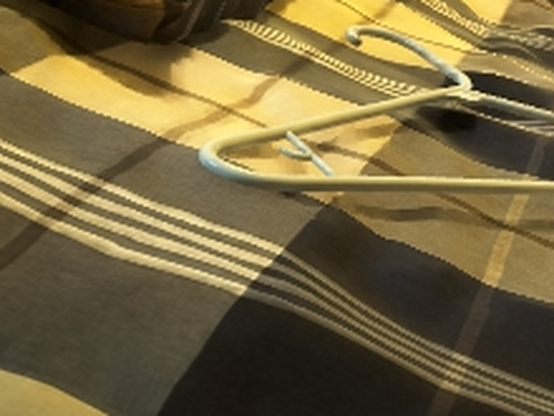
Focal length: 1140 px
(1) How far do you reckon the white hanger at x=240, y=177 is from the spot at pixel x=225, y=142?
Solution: Looks like 3.1 centimeters.
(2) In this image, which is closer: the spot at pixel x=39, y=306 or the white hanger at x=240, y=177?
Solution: The spot at pixel x=39, y=306, it seems.
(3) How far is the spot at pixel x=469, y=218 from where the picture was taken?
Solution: I'd say 53.7 centimeters.
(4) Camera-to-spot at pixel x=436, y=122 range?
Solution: The spot at pixel x=436, y=122 sits about 66.7 centimeters away.
